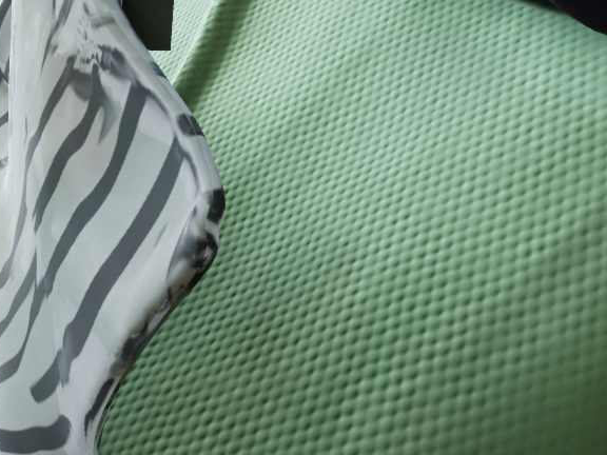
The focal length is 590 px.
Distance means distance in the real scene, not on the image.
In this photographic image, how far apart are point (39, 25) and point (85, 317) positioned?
133mm

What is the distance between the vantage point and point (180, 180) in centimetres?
19.2

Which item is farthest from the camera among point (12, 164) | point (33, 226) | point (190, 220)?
point (12, 164)

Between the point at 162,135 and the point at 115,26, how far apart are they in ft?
0.169

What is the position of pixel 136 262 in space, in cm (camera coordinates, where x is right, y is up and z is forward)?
(-5.8, -1.2, 20.2)

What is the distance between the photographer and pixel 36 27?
10.26 inches

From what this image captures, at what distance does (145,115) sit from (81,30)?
5.5cm

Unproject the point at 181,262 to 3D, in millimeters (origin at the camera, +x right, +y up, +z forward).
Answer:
(-36, -10, 173)

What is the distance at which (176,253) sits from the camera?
0.583ft

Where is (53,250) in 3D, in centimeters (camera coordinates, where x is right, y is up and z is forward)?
(-10.8, -1.0, 25.1)

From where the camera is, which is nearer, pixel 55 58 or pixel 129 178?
pixel 129 178

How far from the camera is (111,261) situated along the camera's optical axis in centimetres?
21.4

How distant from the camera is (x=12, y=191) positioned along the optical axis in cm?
32.0

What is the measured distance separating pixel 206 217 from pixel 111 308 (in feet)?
0.197

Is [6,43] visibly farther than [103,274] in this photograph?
Yes

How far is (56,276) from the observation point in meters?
0.246

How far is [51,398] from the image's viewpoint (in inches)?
9.83

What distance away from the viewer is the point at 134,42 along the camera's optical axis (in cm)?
21.6

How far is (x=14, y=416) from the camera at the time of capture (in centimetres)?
26.8

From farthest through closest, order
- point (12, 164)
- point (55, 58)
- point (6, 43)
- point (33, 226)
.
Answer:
point (6, 43), point (12, 164), point (33, 226), point (55, 58)

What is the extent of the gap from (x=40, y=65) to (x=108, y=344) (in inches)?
5.18

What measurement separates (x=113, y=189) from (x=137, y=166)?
0.017 meters

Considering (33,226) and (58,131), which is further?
(33,226)
